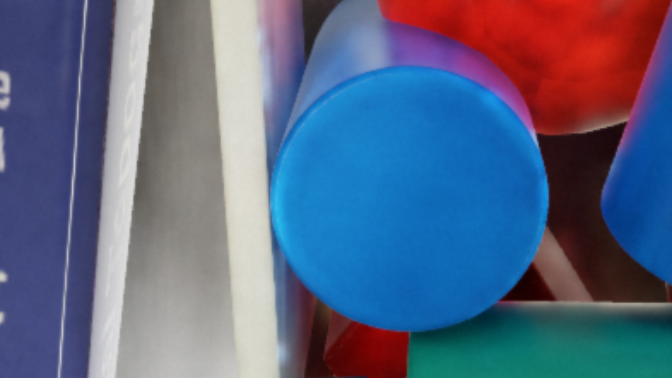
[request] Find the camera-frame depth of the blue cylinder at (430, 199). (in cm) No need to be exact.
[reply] around 16 centimetres
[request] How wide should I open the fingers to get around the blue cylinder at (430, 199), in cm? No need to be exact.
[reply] around 3 centimetres
